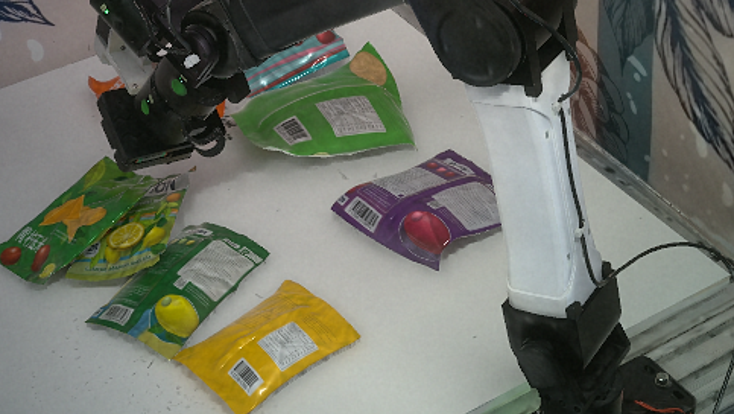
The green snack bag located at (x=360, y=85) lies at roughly 1.41 m from the camera.
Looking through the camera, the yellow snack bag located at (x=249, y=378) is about 1.14 m away.
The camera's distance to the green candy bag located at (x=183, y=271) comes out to 1.23 m.
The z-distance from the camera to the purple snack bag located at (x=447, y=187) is 1.30 m.
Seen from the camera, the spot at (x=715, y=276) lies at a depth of 1.24 m.
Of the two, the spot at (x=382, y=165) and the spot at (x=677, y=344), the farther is the spot at (x=382, y=165).
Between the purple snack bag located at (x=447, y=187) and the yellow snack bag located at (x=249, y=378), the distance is 0.29 m.
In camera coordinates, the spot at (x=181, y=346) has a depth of 1.18 m.
